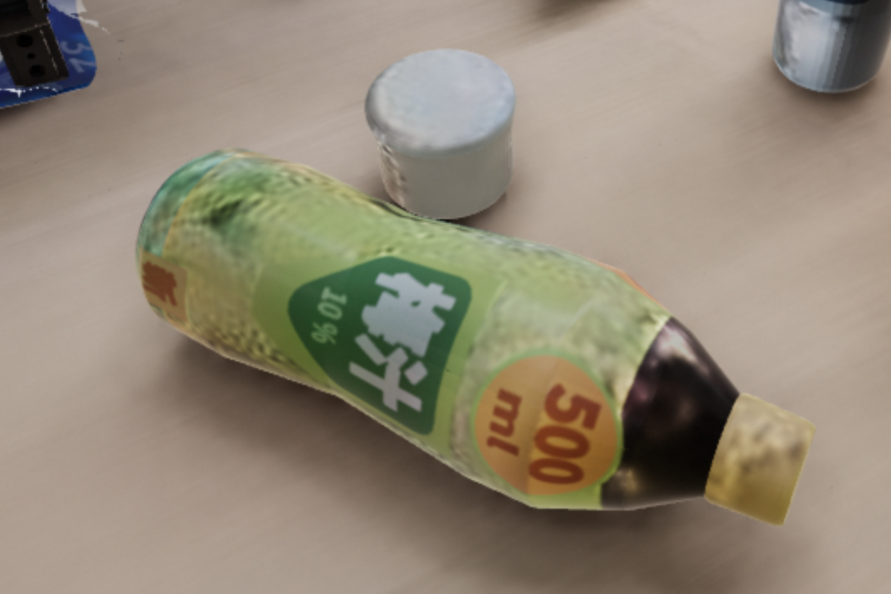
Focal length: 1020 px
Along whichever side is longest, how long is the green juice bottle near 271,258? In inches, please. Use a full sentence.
Tip to tip, the green juice bottle near 271,258 measures about 7.0 inches.
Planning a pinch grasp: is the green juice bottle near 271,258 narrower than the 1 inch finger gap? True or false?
false
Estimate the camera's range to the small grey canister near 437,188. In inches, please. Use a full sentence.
In this image, the depth of the small grey canister near 437,188 is roughly 14.3 inches.
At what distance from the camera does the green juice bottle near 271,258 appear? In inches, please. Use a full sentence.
Measured from the camera, the green juice bottle near 271,258 is 11.4 inches away.
